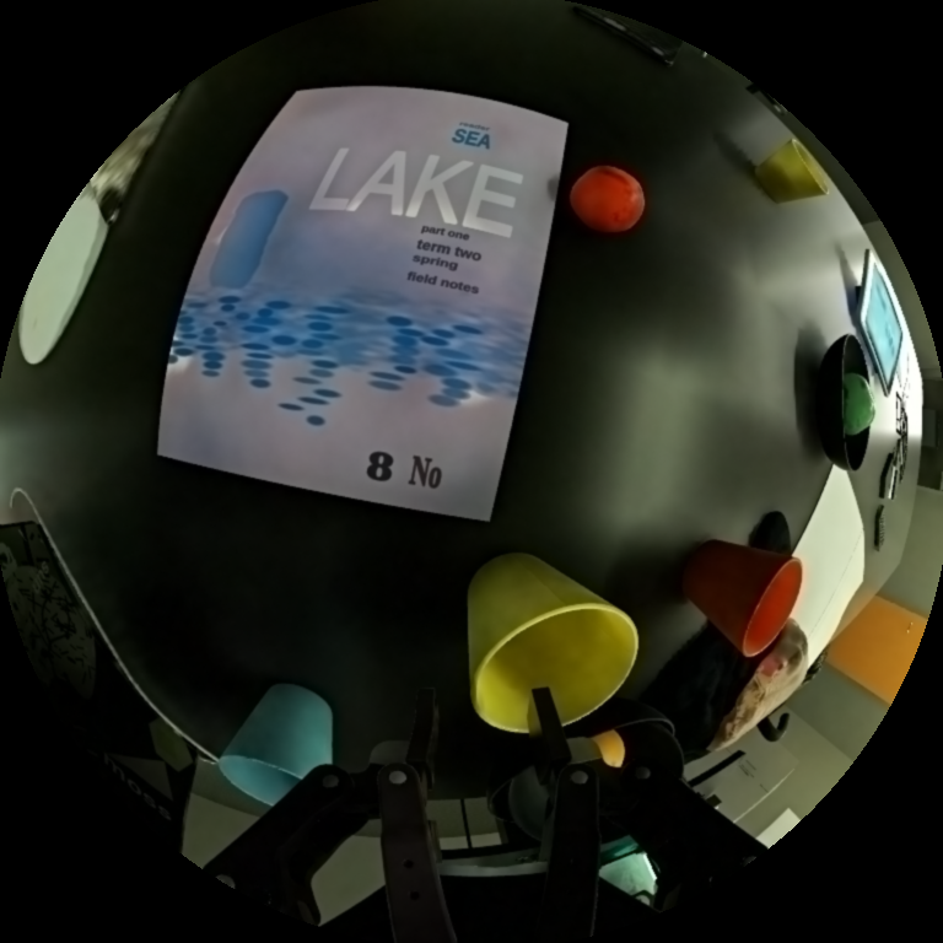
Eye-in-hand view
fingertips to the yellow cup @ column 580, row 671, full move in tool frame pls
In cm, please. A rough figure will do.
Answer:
Measured from the fingertips in the end effector's frame, the yellow cup @ column 580, row 671 lies 5 centimetres to the right, 2 centimetres down and 3 centimetres forward.
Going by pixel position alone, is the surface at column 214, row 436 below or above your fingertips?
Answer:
The surface at column 214, row 436 appears above the fingertips in the 2D image.
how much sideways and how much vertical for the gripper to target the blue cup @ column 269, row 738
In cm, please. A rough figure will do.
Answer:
12 centimetres to the left and 7 centimetres down in the gripper's frame.
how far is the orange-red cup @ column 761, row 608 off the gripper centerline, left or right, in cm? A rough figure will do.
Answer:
23 centimetres to the right to line up with the orange-red cup @ column 761, row 608.
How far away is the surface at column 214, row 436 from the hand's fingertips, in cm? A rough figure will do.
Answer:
It's 19 centimetres.
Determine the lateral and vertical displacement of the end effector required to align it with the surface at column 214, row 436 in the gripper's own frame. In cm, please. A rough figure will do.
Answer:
The alignment correction needed for the surface at column 214, row 436 in the gripper's own frame is 15 centimetres to the left and 11 centimetres up.
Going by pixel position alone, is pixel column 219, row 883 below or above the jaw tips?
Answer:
In the picture, pixel column 219, row 883 is below the jaw tips.
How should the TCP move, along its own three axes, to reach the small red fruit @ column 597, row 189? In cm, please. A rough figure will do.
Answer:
The fingertips will meet the small red fruit @ column 597, row 189 after a gripper-frame move of 7 centimetres to the right, 25 centimetres up and 5 centimetres forward.
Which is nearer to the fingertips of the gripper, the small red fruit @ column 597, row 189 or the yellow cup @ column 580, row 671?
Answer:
The answer is the yellow cup.
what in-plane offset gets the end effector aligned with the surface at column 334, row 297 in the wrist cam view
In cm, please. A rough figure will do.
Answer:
Correction is 8 centimetres to the left and 18 centimetres up.
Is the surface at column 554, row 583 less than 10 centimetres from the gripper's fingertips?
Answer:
Yes
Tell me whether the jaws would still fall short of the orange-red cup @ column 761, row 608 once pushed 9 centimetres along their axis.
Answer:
No
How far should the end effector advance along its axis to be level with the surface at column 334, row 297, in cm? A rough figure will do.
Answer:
Roughly 6 centimetres ahead of the tips.
